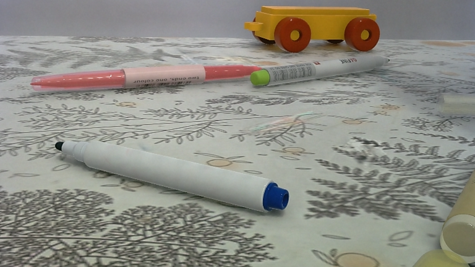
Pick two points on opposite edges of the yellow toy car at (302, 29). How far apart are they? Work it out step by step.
Real size ≈ 10.8 cm
Endpoints: (248, 29), (379, 29)
Size in pixels = 379 - 248 = 131 px
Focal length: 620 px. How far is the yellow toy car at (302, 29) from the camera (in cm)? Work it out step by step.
Depth = focal length · real size / size in pixels = 620 · 10.8 / 131 = 51.1 cm
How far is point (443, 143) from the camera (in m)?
0.255
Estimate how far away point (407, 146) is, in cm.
24.8
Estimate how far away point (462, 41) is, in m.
0.617
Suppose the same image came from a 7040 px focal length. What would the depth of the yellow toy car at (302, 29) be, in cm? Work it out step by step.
Depth = focal length · real size / size in pixels = 7040 · 10.8 / 131 = 580.4 cm
